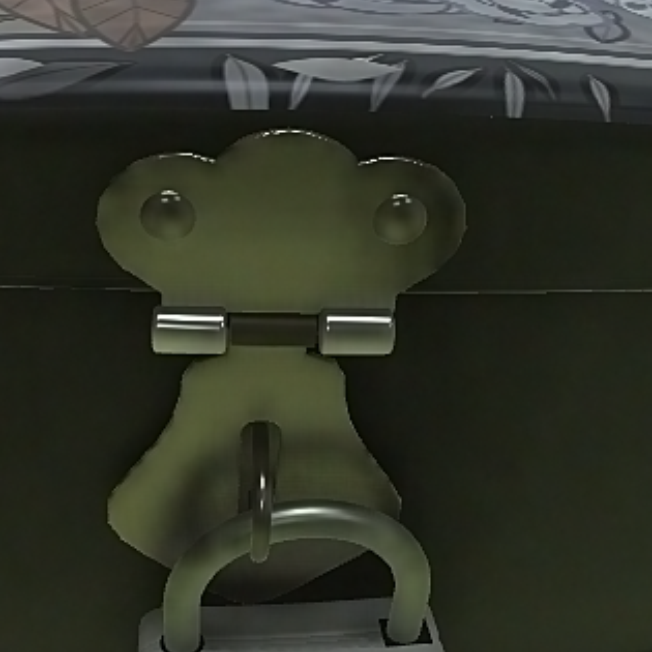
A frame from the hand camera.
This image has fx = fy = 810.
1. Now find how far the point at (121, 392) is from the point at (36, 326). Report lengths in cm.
0.8cm.
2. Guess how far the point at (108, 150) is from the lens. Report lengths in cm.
4.5cm.
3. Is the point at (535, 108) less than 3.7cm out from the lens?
No.
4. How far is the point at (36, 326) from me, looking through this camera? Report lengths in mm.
53mm.
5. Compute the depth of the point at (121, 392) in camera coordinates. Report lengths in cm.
5.7cm.
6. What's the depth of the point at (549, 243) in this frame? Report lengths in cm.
5.2cm.
